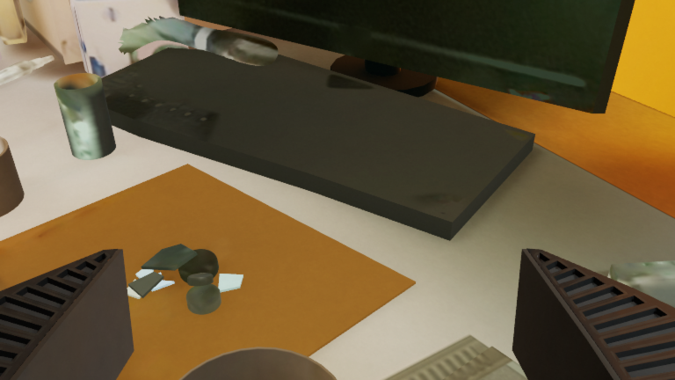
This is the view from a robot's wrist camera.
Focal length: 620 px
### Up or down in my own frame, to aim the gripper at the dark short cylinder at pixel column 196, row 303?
down

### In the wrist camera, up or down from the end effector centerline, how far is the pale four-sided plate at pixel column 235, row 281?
10.9 centimetres down

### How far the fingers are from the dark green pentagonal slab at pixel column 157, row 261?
27.5 centimetres

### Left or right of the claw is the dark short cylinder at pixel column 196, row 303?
left

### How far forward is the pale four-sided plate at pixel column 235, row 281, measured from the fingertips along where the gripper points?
21.8 centimetres

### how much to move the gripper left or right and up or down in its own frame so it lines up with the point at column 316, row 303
0.9 centimetres to the left and 11.6 centimetres down

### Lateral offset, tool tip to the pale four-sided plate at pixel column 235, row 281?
6.3 centimetres to the left

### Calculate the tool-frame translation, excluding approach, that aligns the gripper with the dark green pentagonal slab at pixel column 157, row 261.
11.6 centimetres to the left and 10.0 centimetres down

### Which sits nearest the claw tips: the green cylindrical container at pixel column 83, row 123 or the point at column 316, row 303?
the point at column 316, row 303

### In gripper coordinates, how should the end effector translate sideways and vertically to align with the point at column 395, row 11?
5.6 centimetres to the right and 5.4 centimetres up

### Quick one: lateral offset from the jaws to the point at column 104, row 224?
16.9 centimetres to the left

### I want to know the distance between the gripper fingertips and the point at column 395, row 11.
43.2 centimetres

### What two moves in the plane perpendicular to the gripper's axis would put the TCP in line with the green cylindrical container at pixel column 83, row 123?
21.1 centimetres to the left and 3.5 centimetres down

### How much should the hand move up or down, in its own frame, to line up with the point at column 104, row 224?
9.4 centimetres down

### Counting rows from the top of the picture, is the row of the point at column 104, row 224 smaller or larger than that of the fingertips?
smaller

